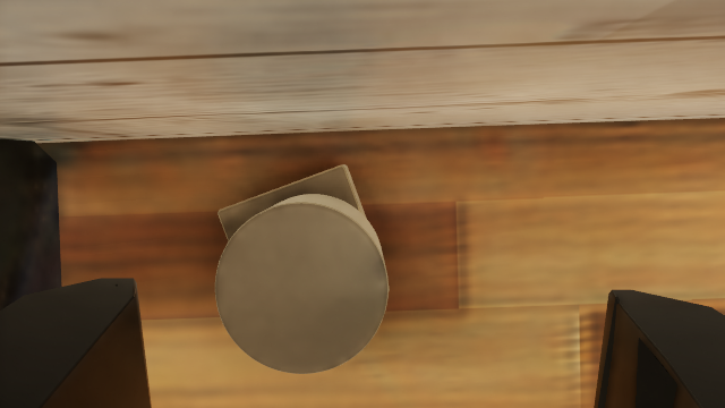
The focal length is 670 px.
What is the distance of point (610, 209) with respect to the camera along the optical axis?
0.171 meters

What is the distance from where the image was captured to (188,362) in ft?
0.569

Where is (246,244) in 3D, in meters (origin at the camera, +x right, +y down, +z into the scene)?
(-0.019, 0.007, 0.112)

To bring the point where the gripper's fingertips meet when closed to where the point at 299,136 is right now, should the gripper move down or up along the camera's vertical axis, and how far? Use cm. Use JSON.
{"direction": "up", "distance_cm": 3.7}

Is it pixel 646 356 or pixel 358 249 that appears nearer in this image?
pixel 646 356

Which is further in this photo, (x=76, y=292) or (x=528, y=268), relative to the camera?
(x=528, y=268)

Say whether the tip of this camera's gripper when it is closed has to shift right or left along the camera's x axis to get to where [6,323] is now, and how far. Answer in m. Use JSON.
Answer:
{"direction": "left", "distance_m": 0.036}

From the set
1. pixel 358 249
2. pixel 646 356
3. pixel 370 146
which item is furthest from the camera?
pixel 370 146

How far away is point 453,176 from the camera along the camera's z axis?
171mm

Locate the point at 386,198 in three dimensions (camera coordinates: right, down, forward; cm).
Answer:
(0.6, -0.1, 17.1)

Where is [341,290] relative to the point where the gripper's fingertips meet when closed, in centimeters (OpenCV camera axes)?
(-0.5, -0.6, 3.3)

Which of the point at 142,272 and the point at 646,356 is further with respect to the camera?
the point at 142,272

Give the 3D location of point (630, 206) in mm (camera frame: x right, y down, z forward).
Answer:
(68, 1, 171)

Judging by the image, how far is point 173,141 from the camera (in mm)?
170

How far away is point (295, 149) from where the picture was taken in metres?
0.170

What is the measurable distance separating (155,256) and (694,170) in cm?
13.9

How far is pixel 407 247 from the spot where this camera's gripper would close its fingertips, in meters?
0.094

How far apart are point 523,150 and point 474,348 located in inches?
2.06

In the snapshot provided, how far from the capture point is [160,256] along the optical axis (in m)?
0.172

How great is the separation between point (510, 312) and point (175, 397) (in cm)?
8.9

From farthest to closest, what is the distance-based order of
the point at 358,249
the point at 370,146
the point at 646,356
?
the point at 370,146
the point at 358,249
the point at 646,356

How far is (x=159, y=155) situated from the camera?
0.170m

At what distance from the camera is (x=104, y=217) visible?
0.171 m

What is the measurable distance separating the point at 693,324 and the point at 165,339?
0.138 metres

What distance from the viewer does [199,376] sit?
174mm

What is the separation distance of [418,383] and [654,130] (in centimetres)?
8.8

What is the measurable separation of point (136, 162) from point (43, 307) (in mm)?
108
